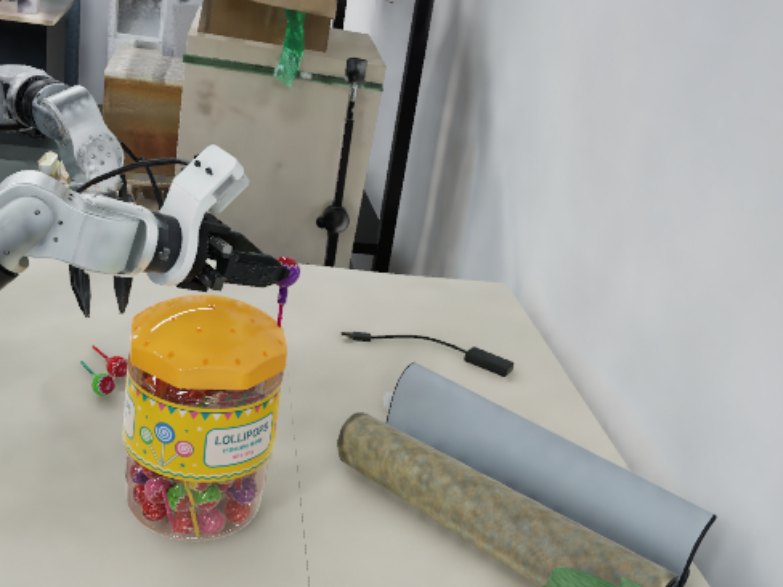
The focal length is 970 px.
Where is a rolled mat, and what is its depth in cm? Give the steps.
Location: (634, 528)
Endpoints: (356, 412), (686, 580)
Size in the image = sqrt((686 - 356)**2 + (580 - 412)**2) = 370 px
Actual size ~ 37.3 cm
Depth = focal length * actual size / size in the image = 970 * 37.3 / 370 = 97.8 cm
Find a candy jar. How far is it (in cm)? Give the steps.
Location: (169, 441)
Endpoints: (123, 443), (269, 459)
Size in the image = sqrt((269 - 123)**2 + (459 - 443)**2) = 147 px
Actual size ~ 13.6 cm
Depth = focal length * actual size / size in the image = 970 * 13.6 / 147 = 89.7 cm
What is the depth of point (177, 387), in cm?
84.3
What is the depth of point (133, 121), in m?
2.473
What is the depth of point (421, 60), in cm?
226.8
